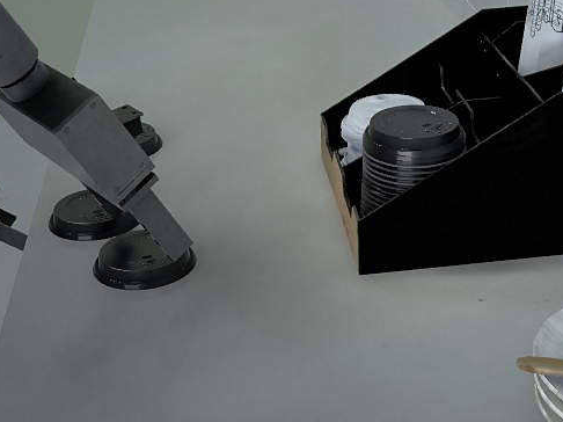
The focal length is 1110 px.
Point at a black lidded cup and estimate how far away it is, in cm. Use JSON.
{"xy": [423, 142], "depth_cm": 94.2}
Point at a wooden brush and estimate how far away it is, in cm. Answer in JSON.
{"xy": [543, 366], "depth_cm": 72.7}
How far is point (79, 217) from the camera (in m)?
1.05
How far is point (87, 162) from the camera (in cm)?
83.0
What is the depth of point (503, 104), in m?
1.06
